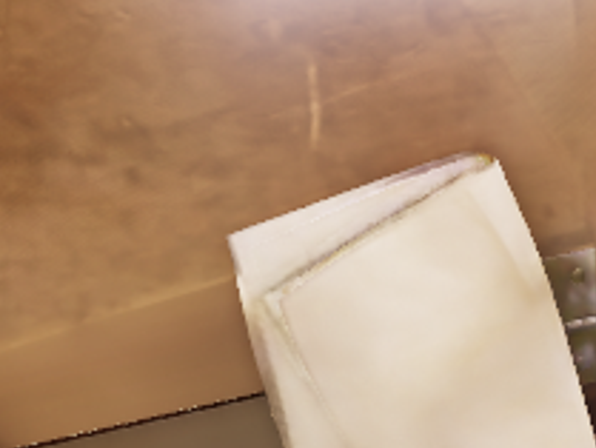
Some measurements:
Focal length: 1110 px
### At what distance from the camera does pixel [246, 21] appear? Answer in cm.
39.5cm

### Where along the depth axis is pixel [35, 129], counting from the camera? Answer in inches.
15.0in

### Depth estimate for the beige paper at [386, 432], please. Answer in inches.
17.2in

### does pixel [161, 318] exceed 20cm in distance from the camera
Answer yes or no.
yes

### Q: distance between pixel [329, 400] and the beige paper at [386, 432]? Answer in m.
0.030m

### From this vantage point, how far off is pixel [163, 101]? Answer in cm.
39.2cm

